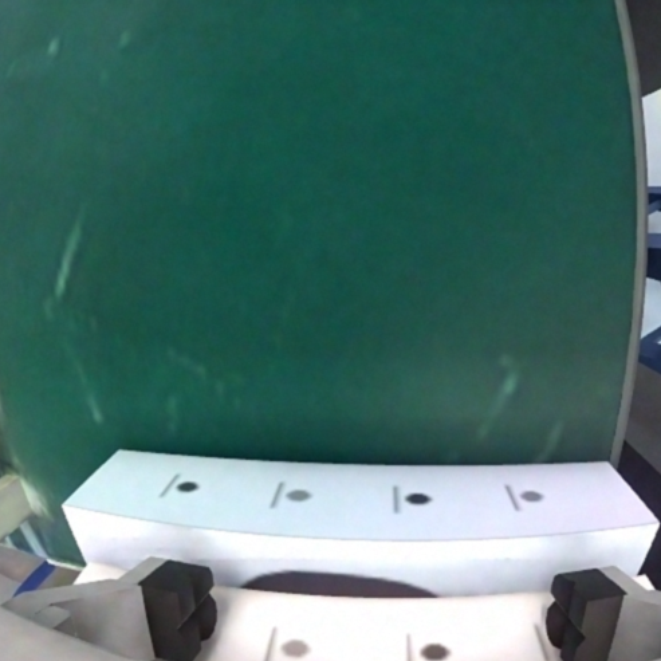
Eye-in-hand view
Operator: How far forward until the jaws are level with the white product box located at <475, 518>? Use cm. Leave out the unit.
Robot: 1.2
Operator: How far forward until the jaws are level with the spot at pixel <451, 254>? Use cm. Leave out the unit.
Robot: 1.8
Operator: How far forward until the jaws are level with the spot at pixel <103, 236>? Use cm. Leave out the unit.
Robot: 1.4
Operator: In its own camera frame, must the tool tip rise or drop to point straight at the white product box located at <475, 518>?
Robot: up
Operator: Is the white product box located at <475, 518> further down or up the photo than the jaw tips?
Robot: up
